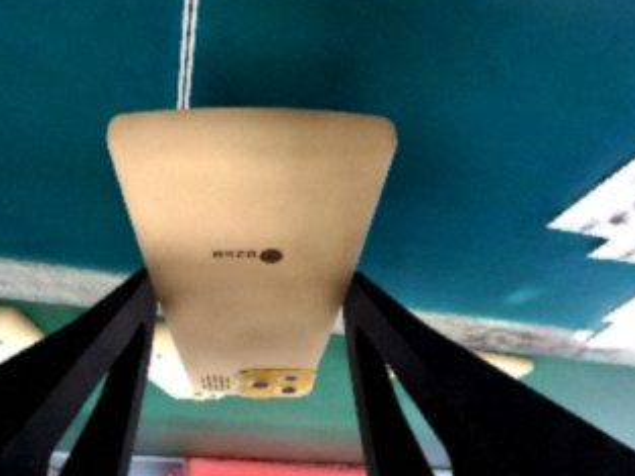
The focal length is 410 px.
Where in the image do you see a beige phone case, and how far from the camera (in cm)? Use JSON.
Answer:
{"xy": [295, 221], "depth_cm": 8.6}

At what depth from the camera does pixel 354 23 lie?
0.12 meters

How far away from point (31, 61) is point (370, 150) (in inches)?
4.39

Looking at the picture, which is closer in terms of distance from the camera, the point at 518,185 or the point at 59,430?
the point at 59,430

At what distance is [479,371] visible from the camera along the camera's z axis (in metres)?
0.07

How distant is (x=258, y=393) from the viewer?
16.6 centimetres

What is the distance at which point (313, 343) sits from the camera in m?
0.13

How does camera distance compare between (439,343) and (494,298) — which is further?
(494,298)

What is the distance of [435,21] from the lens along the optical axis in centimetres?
12.6

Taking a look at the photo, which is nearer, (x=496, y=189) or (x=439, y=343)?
(x=439, y=343)

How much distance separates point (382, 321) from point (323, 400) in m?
0.35

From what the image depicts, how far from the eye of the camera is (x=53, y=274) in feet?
0.66

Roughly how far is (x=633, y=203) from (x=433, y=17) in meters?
0.12

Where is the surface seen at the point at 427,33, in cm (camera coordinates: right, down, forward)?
(3.0, -5.9, 12.8)

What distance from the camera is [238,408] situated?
41.5cm

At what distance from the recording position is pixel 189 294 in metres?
0.10

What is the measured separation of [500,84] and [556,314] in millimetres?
191

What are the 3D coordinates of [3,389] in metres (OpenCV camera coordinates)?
(-0.045, 0.022, 0.052)
